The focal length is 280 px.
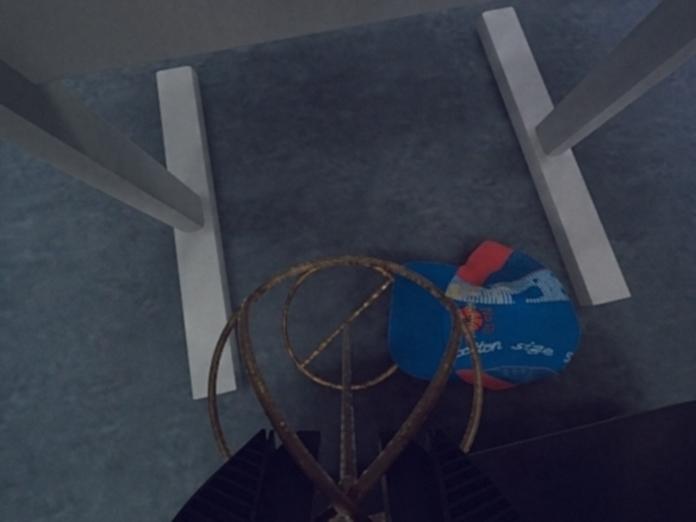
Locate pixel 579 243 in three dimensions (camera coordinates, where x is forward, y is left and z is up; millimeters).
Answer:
(418, -341, 27)

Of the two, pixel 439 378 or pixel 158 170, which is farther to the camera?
pixel 158 170

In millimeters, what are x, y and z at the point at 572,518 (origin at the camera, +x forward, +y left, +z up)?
(196, -155, -178)

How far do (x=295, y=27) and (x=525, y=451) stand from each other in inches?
16.56

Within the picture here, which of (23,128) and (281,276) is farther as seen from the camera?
(23,128)

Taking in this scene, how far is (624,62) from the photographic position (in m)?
0.311

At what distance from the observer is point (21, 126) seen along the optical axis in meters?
0.190

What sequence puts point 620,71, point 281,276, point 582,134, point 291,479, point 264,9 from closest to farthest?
point 291,479
point 281,276
point 264,9
point 620,71
point 582,134

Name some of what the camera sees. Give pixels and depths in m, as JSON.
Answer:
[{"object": "gold wire stand", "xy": [340, 506], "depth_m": 0.085}]

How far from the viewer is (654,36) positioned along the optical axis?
0.281 metres

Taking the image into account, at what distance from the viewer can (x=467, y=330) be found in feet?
0.534

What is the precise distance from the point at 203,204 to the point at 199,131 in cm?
12.8

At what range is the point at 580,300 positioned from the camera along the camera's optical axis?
1.384ft

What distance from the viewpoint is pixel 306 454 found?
0.293ft

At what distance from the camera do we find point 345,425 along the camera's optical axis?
5.01 inches

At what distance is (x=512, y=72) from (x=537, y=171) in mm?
177

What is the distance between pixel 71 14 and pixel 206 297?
309mm

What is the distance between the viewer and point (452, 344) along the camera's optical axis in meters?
0.117
